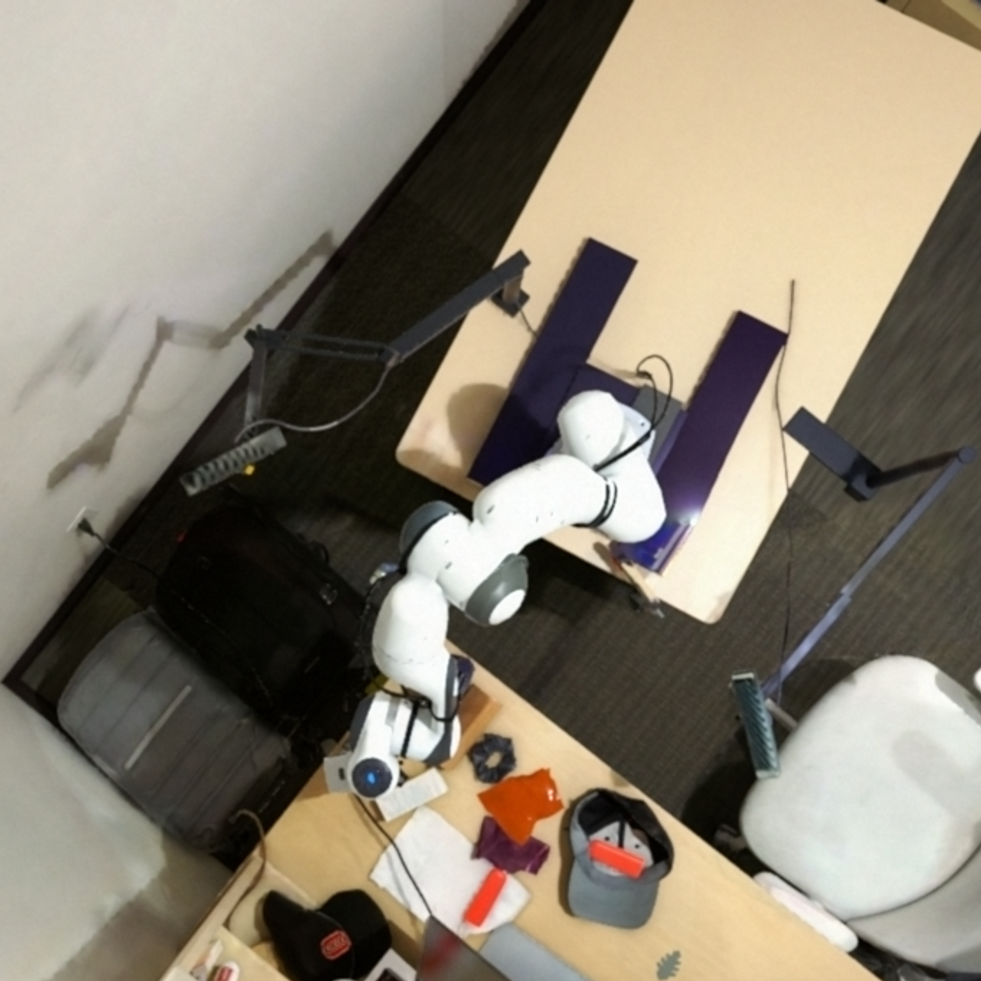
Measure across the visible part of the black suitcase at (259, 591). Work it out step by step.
True span ≈ 50.4 cm
Endpoints: (187, 530), (347, 665)
Span in the image = √((347 - 187)² + (665 - 530)²) = 209 px
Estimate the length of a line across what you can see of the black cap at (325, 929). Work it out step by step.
True span ≈ 21.5 cm
Endpoints: (275, 950), (380, 908)
Span in the image = √((380 - 275)² + (950 - 908)²) = 113 px
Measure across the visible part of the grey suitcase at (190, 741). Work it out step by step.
True span ≈ 55.7 cm
Endpoints: (90, 652), (263, 806)
Span in the image = √((263 - 90)² + (806 - 652)²) = 232 px
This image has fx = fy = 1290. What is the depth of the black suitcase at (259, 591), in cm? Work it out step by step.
Distance from the camera = focal length × true span / span in the image = 1290 × 50.4 / 209 = 311.1 cm
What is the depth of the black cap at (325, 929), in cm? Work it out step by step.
Distance from the camera = focal length × true span / span in the image = 1290 × 21.5 / 113 = 245.4 cm
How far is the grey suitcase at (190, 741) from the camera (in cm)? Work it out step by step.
Distance from the camera = focal length × true span / span in the image = 1290 × 55.7 / 232 = 309.7 cm
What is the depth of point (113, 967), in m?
2.270
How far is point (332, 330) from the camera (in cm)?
330.8
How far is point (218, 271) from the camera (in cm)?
252.7
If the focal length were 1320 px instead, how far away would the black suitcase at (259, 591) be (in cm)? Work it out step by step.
Distance from the camera = focal length × true span / span in the image = 1320 × 50.4 / 209 = 318.3 cm
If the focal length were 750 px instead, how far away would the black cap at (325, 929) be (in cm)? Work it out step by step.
Distance from the camera = focal length × true span / span in the image = 750 × 21.5 / 113 = 142.7 cm
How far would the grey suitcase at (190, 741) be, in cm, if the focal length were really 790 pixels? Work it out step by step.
Distance from the camera = focal length × true span / span in the image = 790 × 55.7 / 232 = 189.7 cm
